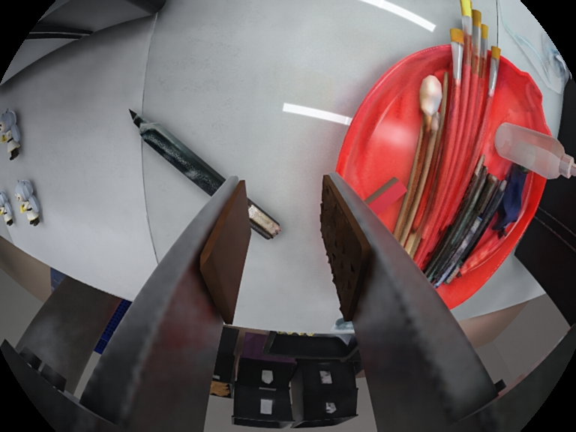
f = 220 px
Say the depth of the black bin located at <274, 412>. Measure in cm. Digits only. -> 97.4
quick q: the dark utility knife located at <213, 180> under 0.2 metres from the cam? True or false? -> True
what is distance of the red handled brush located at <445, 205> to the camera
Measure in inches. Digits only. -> 5.7
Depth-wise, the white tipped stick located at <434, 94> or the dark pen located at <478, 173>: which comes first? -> white tipped stick
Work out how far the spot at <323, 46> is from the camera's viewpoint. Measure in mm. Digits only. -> 105
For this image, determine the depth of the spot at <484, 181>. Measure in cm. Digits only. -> 13.6
